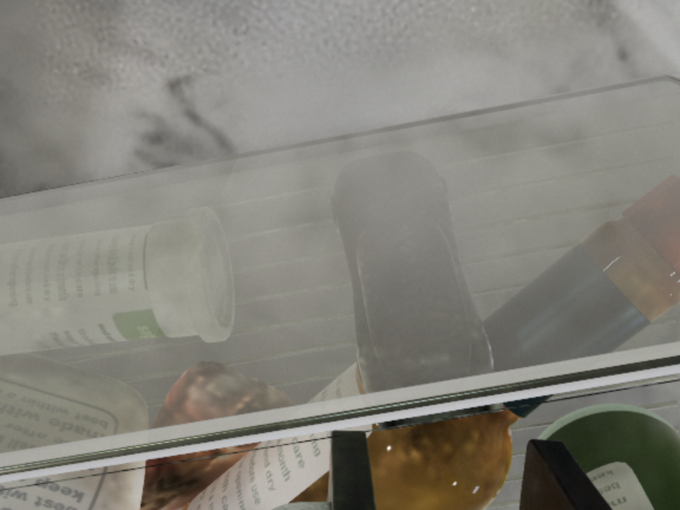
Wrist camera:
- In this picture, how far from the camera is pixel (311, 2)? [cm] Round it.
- ~20 cm.
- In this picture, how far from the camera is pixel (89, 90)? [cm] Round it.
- ~21 cm.
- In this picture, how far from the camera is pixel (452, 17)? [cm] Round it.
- ~20 cm.
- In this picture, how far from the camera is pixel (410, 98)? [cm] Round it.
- ~21 cm.
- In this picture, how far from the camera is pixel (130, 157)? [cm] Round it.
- ~21 cm.
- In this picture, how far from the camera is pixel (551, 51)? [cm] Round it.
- ~20 cm.
